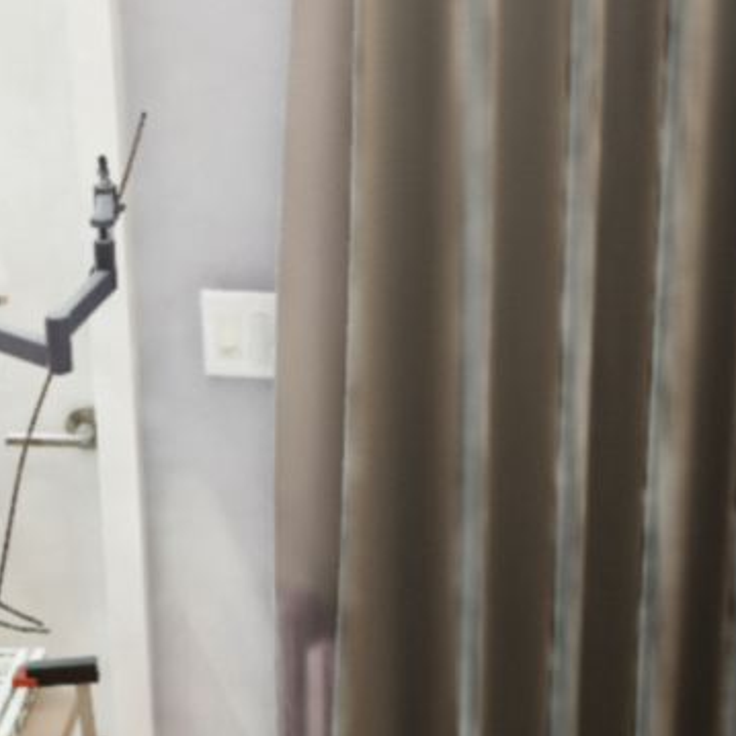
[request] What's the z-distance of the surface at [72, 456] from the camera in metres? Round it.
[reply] 3.0
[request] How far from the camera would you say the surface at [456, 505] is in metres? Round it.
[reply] 2.7
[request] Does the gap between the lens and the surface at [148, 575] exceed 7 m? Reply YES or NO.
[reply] NO.
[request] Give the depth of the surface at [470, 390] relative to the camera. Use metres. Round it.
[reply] 2.6
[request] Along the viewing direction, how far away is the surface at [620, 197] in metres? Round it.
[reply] 2.4
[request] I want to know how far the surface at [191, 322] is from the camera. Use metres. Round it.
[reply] 2.7
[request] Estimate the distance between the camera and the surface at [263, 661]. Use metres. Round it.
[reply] 2.8
